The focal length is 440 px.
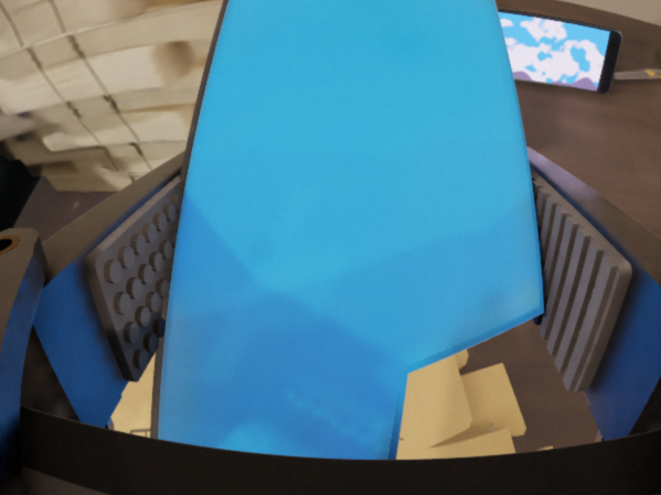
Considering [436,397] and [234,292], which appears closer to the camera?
[234,292]

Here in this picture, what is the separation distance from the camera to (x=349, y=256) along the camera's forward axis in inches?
2.74

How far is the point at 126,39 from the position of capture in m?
0.198

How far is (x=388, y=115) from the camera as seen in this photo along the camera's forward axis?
0.077 metres

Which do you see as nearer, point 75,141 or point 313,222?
point 313,222

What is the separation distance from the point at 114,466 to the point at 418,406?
0.640 feet

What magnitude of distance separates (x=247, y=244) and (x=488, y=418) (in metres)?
0.184

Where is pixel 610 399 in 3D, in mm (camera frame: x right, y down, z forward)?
(37, 21, 48)

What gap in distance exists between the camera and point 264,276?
2.74 inches

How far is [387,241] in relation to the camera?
0.229ft

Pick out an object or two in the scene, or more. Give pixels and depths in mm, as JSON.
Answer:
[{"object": "blue tape dispenser", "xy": [320, 202], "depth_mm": 73}, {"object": "black phone", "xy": [564, 61], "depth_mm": 379}]

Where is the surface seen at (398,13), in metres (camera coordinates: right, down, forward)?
(0.015, -0.051, 0.085)

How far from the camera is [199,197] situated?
7.5cm

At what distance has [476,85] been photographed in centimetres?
7.8

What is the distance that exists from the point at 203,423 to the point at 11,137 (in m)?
0.335

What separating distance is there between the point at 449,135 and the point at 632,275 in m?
0.042

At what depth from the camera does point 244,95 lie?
0.081 metres

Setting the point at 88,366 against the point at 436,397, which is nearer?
the point at 88,366
